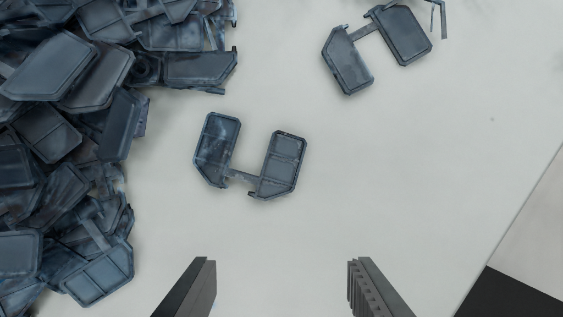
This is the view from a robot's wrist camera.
**The loose dark grey panel at (395,34) is how far from the camera? (Unit: inches) Leave out the unit.**
8.5

**The point at (143,34) is how far from the camera? (Unit: inches) Leave out the unit.**
7.7

**The point at (187,18) is how far from the camera? (Unit: inches) Leave out the unit.**
7.8

**The point at (117,228) is how far from the camera? (Unit: inches) Leave out the unit.**
7.8

**To center the point at (143,34) on the gripper's axis, what sideways and vertical motion is required? (Unit: inches)**
left: 3.1 and up: 3.9

